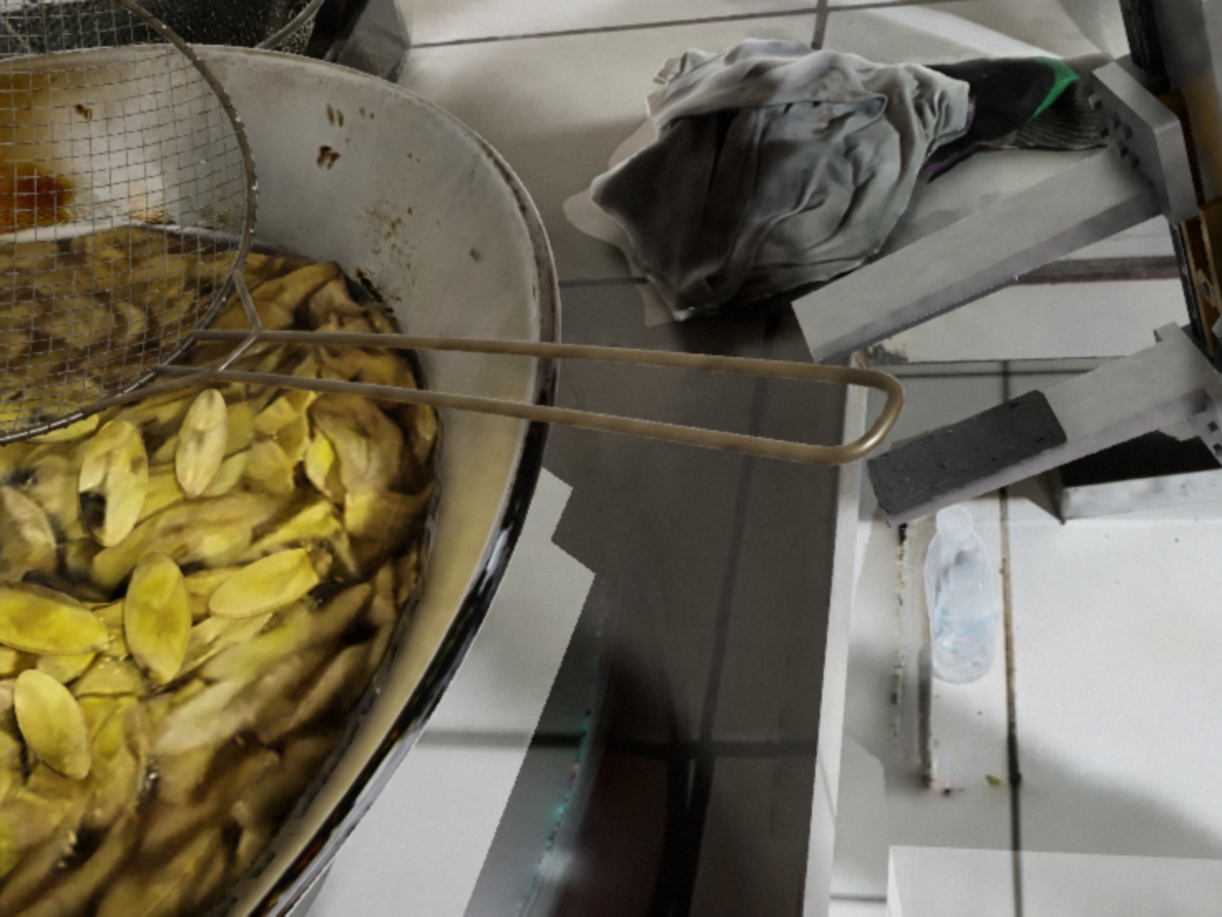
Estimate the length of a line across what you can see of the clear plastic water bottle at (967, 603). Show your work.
Actual size ≈ 5.8 cm
Edges: (928, 605), (994, 602)
Apparent size = √((994 − 928)² + (605 − 602)²) = 66 px
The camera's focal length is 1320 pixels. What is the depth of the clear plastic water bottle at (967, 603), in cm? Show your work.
Distance from the camera = focal length × actual size ÷ apparent size = 1320 × 5.8 ÷ 66 = 116.0 cm
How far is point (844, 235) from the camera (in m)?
0.763
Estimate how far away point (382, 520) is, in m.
0.465
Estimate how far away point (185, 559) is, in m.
0.460
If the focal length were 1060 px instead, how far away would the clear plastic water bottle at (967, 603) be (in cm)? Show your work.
Distance from the camera = focal length × actual size ÷ apparent size = 1060 × 5.8 ÷ 66 = 93.2 cm
